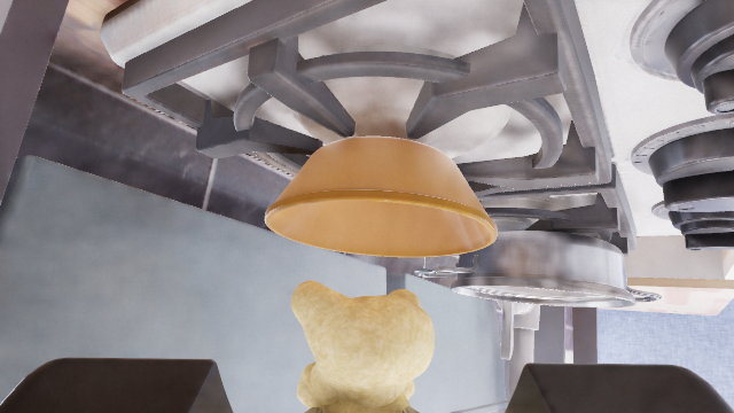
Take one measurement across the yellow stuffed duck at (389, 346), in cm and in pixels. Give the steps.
Actual size ≈ 4.0 cm
Opposite edges: (309, 346), (434, 346)
Apparent size = 434 - 309 = 125 px
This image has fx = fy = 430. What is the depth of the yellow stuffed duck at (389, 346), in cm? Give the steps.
Depth = focal length × actual size / apparent size = 430 × 4.0 / 125 = 13.8 cm
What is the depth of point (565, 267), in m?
0.208
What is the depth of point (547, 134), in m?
0.129
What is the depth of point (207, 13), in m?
0.119
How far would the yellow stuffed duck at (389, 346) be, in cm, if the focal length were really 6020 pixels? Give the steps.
Depth = focal length × actual size / apparent size = 6020 × 4.0 / 125 = 192.6 cm
